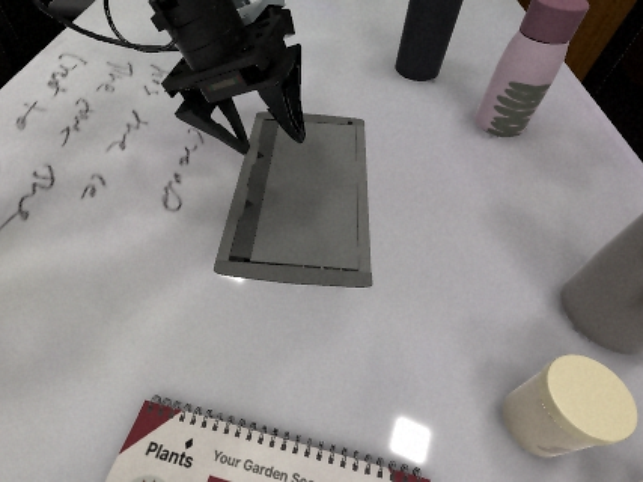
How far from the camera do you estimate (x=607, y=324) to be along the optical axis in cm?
31.8

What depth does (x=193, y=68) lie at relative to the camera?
0.988ft

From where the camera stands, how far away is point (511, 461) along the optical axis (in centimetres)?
27.6

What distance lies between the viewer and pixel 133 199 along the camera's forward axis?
40.8 cm

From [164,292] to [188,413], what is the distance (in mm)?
117

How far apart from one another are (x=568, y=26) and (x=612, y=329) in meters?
0.324

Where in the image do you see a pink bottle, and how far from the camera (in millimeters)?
(524,67), 453 millimeters

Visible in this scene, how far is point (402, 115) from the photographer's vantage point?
547 millimetres

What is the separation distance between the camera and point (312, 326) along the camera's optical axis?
0.330 metres

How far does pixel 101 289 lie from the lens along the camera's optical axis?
1.103 feet

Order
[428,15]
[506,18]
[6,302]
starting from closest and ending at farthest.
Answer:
[6,302] → [428,15] → [506,18]

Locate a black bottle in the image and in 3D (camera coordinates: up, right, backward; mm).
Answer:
(425, 47), at (289, 155, -565)

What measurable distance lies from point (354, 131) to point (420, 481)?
402mm

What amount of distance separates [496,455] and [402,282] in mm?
154

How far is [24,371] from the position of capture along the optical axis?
287mm

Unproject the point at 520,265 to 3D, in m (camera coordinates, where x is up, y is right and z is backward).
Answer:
(-0.025, 0.202, -0.389)

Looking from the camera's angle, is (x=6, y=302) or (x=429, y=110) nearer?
(x=6, y=302)

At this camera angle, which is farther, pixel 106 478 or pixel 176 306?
pixel 176 306

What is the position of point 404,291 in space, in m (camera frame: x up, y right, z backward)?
(-0.048, 0.079, -0.359)
